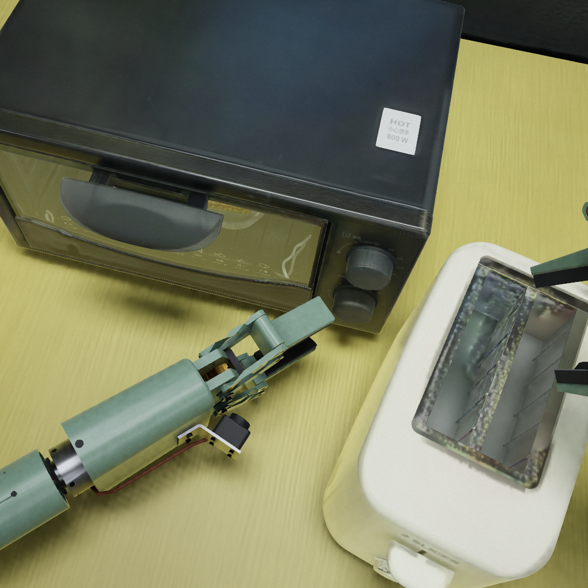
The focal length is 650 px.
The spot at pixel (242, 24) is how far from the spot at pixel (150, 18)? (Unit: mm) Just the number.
73
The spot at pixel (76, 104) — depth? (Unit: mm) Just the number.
469
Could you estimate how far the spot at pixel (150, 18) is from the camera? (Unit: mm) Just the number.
515
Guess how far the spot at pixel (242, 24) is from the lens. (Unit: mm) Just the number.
520
